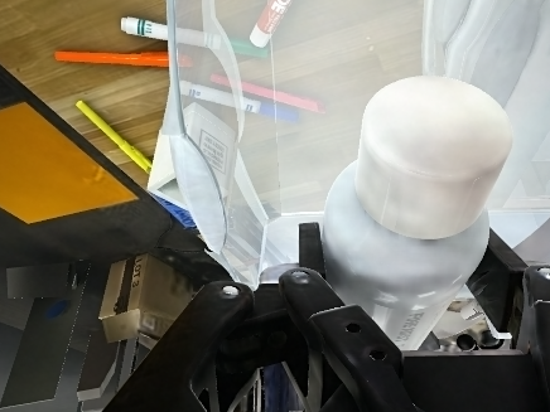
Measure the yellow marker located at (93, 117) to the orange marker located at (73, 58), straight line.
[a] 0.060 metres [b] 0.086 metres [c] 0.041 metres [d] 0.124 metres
[b] 0.086 metres
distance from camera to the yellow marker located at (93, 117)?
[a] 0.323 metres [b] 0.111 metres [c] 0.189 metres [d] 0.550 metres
[d] 0.550 metres
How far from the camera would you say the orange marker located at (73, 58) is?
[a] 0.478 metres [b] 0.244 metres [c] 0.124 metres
[a] 0.478 metres
